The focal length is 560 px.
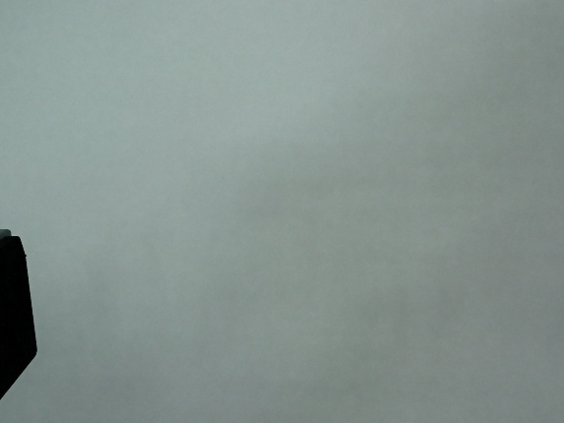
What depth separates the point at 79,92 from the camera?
156mm

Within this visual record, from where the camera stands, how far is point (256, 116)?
157mm

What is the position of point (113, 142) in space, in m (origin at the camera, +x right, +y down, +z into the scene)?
(-0.047, -0.019, 0.159)

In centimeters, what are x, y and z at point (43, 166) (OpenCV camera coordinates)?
(-6.8, -1.3, 16.1)

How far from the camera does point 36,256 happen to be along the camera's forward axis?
6.62 inches

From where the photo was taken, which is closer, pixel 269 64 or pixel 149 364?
pixel 269 64

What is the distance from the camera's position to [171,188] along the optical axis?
6.40 inches

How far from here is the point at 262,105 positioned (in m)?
0.156

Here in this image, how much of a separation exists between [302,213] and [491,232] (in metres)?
0.056

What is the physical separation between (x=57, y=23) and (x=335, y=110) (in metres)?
0.078

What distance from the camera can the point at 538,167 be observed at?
160 millimetres

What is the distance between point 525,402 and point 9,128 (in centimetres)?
17.7

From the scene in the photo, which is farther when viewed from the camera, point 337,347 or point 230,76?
point 337,347

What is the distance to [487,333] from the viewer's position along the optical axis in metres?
0.174

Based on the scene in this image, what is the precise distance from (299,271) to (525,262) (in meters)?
0.067

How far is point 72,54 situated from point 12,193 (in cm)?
4.4

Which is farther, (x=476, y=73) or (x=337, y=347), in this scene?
(x=337, y=347)

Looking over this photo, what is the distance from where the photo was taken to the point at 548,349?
175 mm

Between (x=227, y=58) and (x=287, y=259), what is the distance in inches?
2.35

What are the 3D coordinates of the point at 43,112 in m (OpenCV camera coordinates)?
(-0.066, -0.027, 0.157)

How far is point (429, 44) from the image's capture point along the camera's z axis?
0.498 feet
